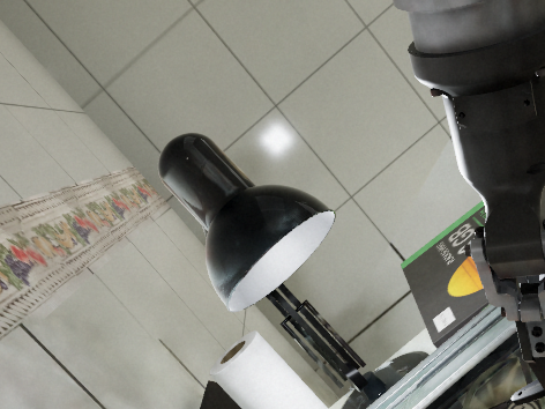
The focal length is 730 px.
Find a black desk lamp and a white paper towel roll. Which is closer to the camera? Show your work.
Black desk lamp: pixel (262, 240), depth ≈ 55.8 cm
White paper towel roll: pixel (274, 396), depth ≈ 79.0 cm
Compare the depths: 55.8 < 79.0
Closer to the camera: black desk lamp
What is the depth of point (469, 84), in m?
0.293
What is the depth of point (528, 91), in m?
0.298
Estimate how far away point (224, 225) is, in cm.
57.6
